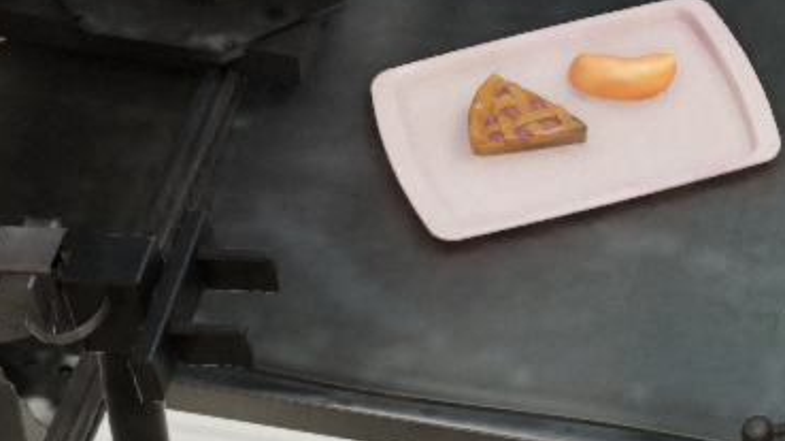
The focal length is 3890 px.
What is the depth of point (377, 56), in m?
2.346
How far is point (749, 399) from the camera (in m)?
2.156
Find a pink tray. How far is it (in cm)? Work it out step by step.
Location: (509, 188)
Edge pixels: (389, 162), (755, 71)
Span in pixels = √((755 − 389)² + (162 − 71)²) = 377 px
Actual span ≈ 22.6 cm
Distance = focal length × actual span / span in pixels = 3890 × 22.6 / 377 = 233.2 cm
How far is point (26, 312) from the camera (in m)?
1.799
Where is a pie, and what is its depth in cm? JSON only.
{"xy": [509, 107], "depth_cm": 229.0}
